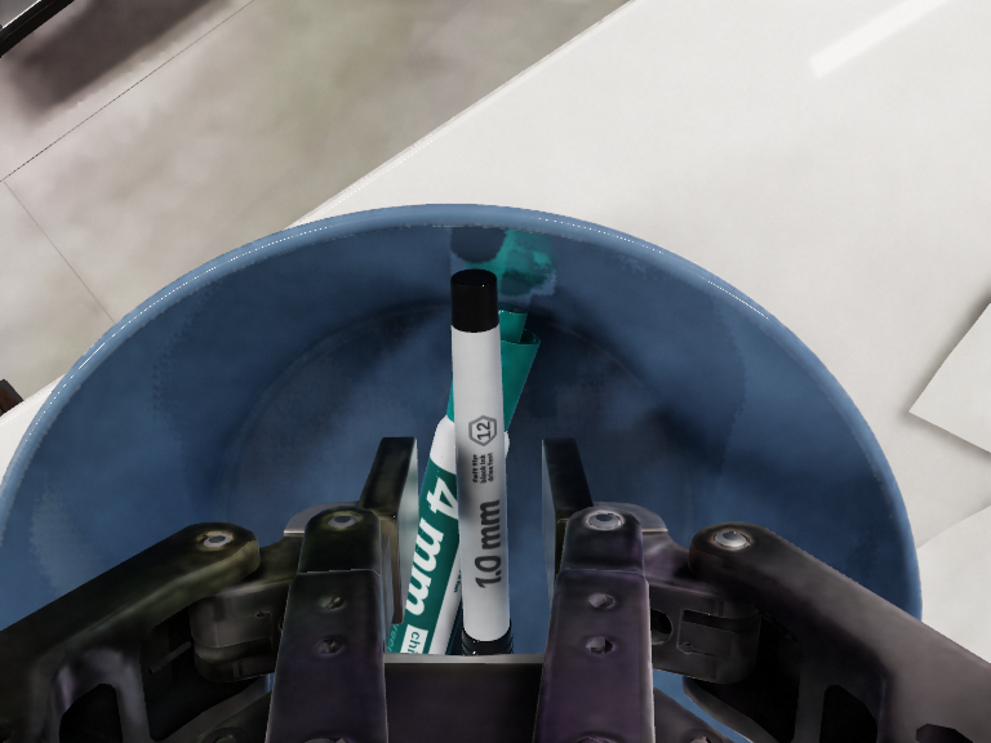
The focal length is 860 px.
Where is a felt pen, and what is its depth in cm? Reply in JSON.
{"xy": [487, 453], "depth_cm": 17.6}
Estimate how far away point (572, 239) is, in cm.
13.9
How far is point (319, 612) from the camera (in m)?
0.10
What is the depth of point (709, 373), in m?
0.18
